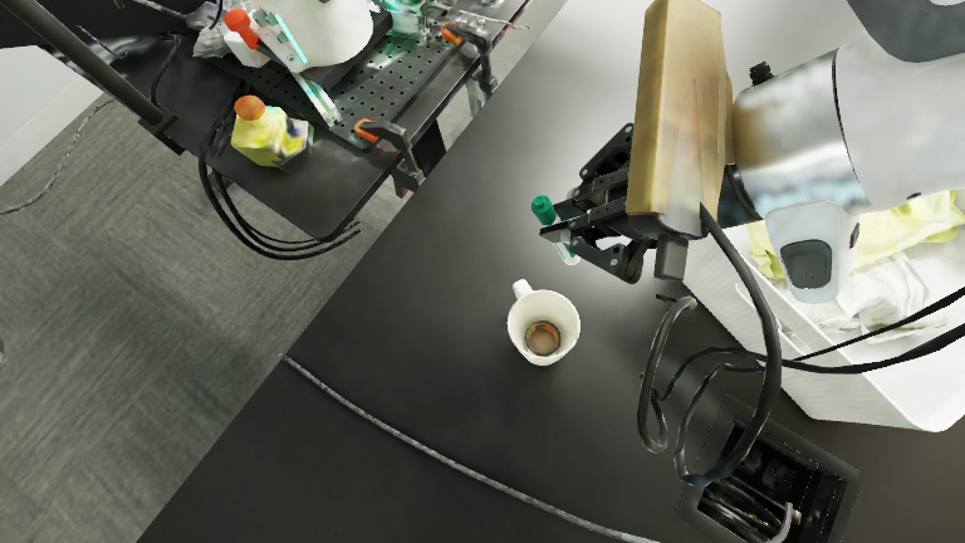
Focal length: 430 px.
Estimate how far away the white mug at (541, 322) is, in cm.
50.0
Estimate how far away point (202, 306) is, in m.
1.482
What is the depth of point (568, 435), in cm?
54.8
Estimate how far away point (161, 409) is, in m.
1.367
